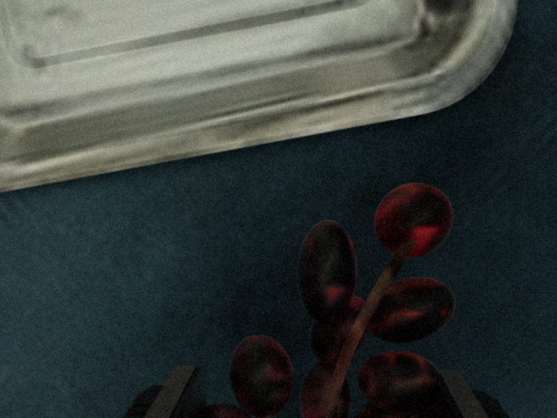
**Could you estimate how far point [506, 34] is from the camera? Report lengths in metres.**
0.175 meters

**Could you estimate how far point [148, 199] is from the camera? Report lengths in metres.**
0.201 meters

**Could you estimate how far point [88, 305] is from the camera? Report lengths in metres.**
0.206 meters

